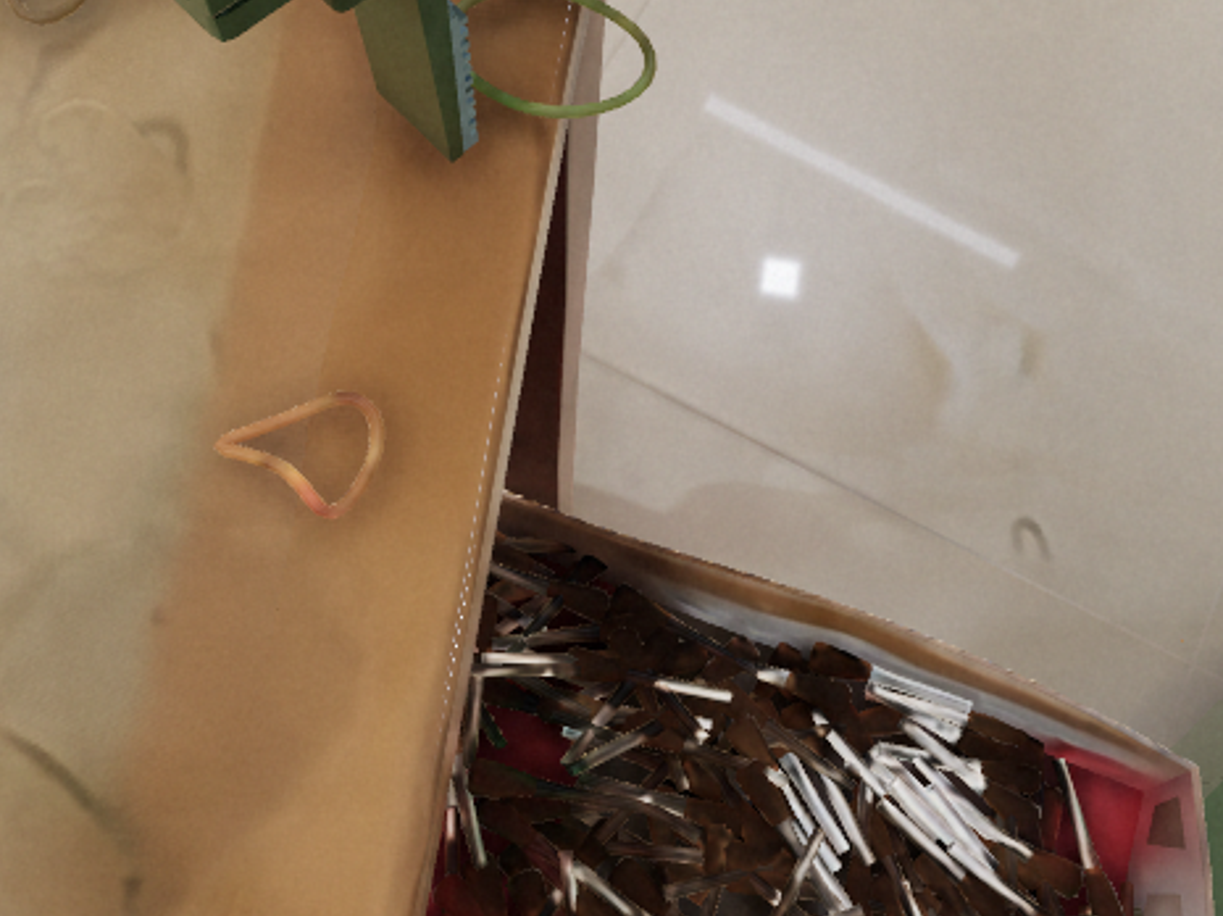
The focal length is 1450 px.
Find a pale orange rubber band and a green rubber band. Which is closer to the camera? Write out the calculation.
Pale orange rubber band: at (359, 488), depth ≈ 28.0 cm
Green rubber band: at (598, 6), depth ≈ 32.9 cm
Depths: 28.0 < 32.9
Closer to the camera: pale orange rubber band
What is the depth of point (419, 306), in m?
0.30
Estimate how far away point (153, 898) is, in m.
0.25
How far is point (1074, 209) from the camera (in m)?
1.20
